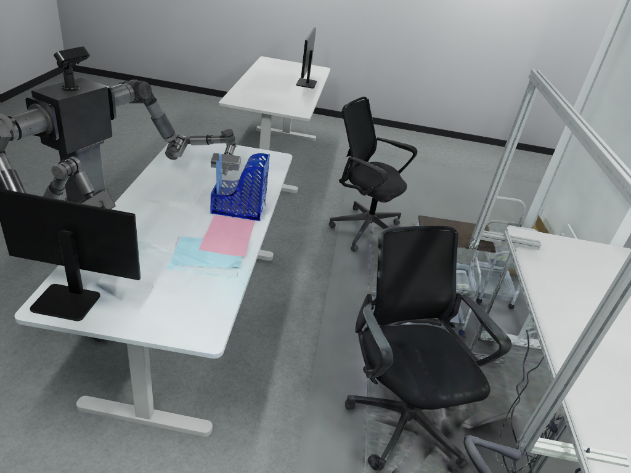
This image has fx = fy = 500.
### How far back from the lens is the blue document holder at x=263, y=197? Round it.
2.6 m

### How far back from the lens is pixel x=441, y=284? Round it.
2.4 m

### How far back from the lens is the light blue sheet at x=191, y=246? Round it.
2.4 m

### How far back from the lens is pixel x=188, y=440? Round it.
2.4 m

